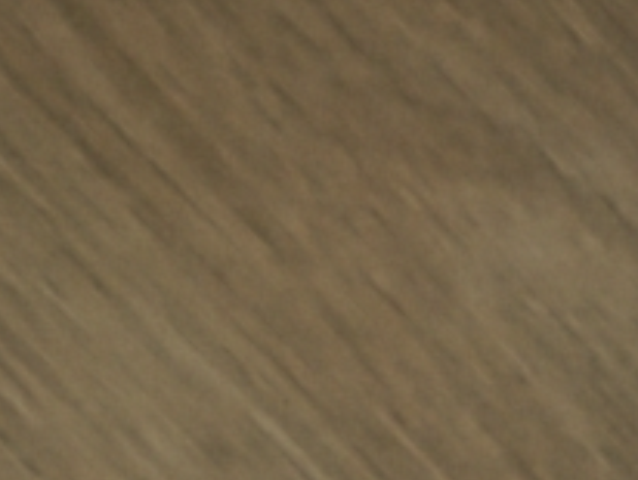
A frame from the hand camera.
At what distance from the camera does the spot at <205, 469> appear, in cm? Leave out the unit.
22.9

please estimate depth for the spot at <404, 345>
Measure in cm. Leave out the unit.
22.5

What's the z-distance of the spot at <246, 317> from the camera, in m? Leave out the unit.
0.224

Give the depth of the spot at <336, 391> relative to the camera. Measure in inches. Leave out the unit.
8.9

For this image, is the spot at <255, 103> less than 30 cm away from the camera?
Yes.

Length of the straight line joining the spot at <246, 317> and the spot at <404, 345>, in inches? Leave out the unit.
0.7

